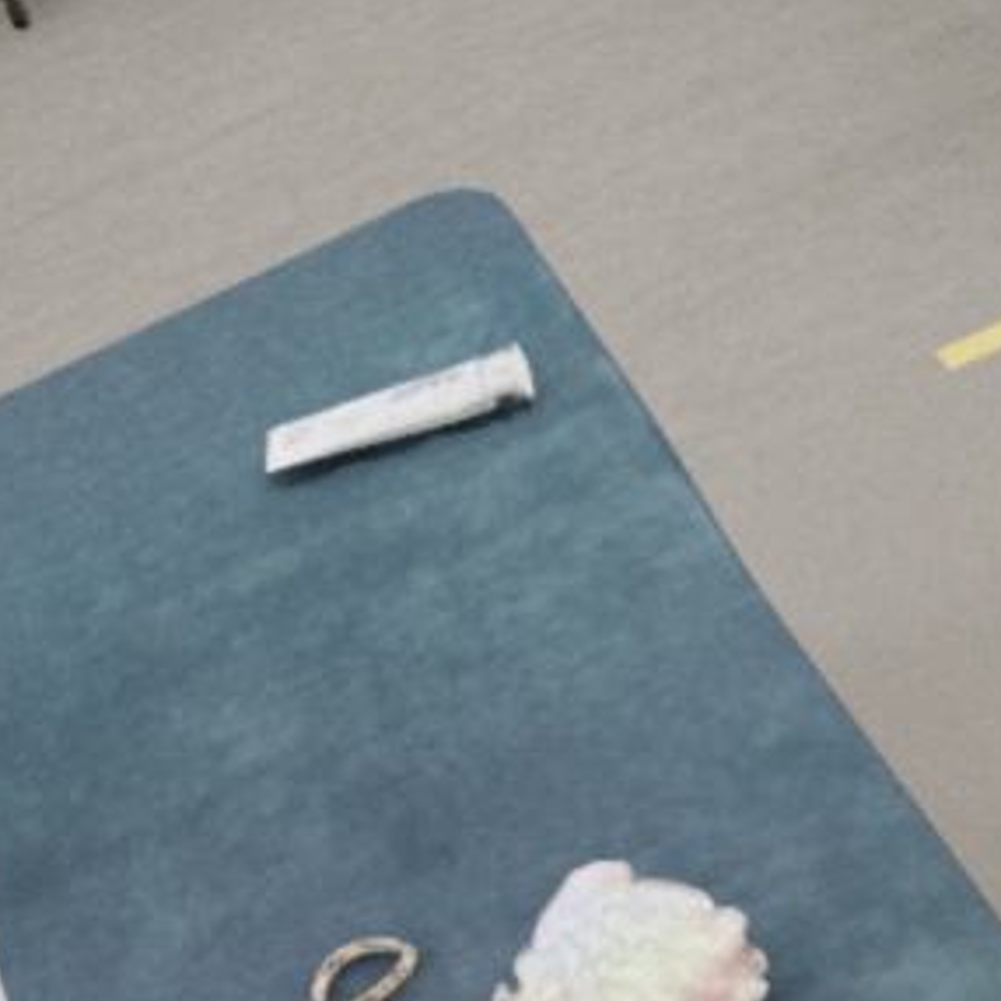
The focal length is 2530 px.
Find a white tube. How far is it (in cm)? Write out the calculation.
Pixel: (400, 411)
Edges: (266, 457), (486, 383)
Size in pixels = sqrt((486 - 266)**2 + (457 - 383)**2) = 232 px
Physical size ~ 15.5 cm
Distance from the camera = focal length * physical size / size in pixels = 2530 * 15.5 / 232 = 169.0 cm
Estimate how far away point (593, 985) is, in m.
1.10
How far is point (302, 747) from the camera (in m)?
1.42
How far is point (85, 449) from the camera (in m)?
1.77
